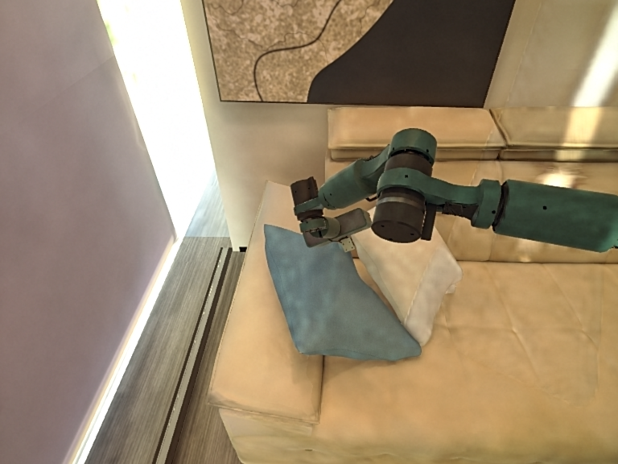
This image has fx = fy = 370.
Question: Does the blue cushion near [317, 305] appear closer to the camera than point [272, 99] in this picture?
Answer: Yes

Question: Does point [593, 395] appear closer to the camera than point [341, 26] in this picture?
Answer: Yes

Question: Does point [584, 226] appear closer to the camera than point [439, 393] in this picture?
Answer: Yes

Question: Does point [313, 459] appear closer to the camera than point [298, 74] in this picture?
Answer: Yes

